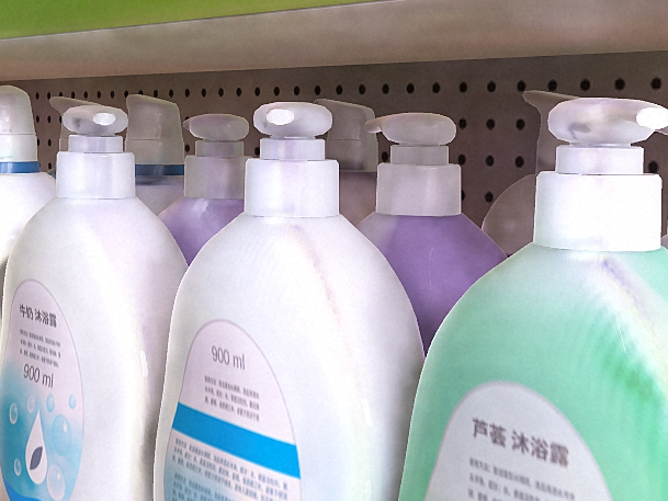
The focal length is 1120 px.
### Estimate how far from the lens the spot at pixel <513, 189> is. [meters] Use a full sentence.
The spot at pixel <513, 189> lies at roughly 0.637 m from the camera.

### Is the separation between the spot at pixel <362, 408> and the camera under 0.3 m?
no

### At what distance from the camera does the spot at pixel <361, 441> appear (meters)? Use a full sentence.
The camera sees the spot at pixel <361, 441> at a depth of 0.379 m.

